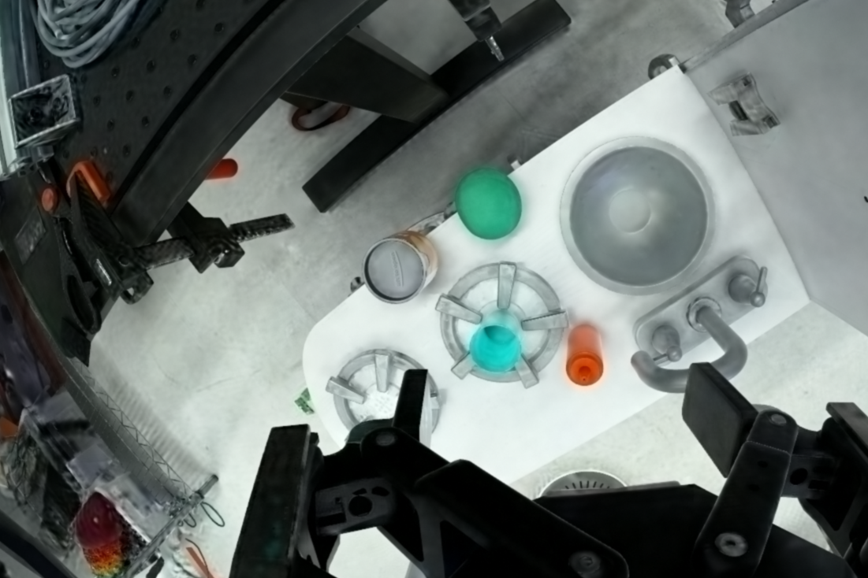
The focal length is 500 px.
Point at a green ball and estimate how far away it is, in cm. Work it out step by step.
Pixel: (480, 191)
Endpoints: (472, 170), (505, 236)
Span in pixels = sqrt((505 - 472)**2 + (236 - 170)**2) = 74 px
Real span ~ 7.1 cm
Distance = focal length * real span / span in pixels = 500 * 7.1 / 74 = 48.0 cm
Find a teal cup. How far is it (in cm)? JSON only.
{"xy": [490, 352], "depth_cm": 50.7}
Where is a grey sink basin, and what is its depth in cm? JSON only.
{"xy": [637, 184], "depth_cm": 53.0}
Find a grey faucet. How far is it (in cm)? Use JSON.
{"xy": [731, 368], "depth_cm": 36.7}
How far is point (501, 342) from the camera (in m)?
0.53
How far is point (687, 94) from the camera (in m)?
0.44
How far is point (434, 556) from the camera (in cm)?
9.8
